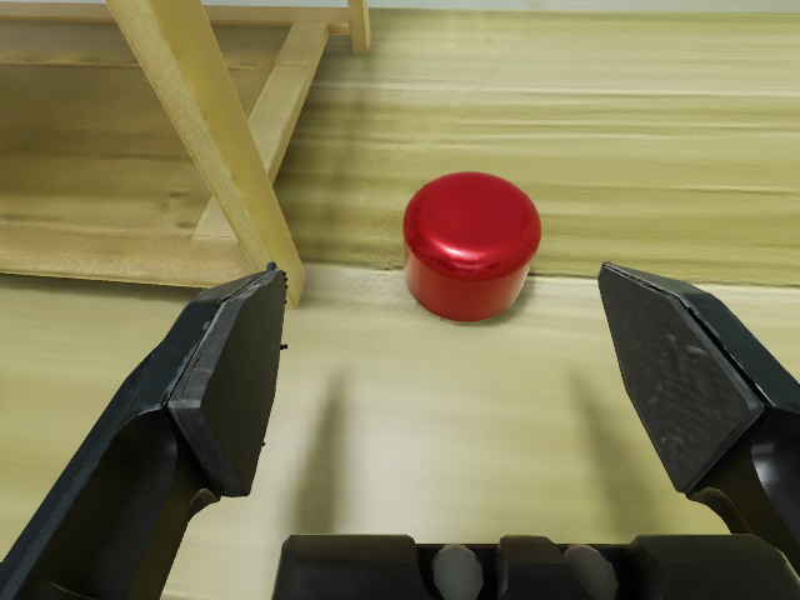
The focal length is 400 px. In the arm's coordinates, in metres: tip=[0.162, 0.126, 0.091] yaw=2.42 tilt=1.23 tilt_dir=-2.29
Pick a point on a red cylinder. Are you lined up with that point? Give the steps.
Red cylinder: at (454, 300)
Going straight down, the gripper lands at: (429, 361)
Offset right in the image ≈ 0.010 m
Offset up in the image ≈ 0.018 m
Image right, in the arm's axes = (cos(yaw), sin(yaw)) = (cos(2.42), sin(2.42)) = (-0.751, 0.661)
Image up, in the arm's axes = (-sin(yaw), cos(yaw)) = (-0.661, -0.751)
Move = offset right × image right + offset up × image up = 0.010 × (-0.751, 0.661) + 0.018 × (-0.661, -0.751) = (-0.019, -0.007) m
New position = tip + move = (0.162, 0.126) + (-0.019, -0.007) = (0.143, 0.119) m
Distance to move = √((-0.019)² + (-0.007)²) = 0.02025 m
Lined up (within 0.02 m)? 0.02025 ≥ 0.02, so no
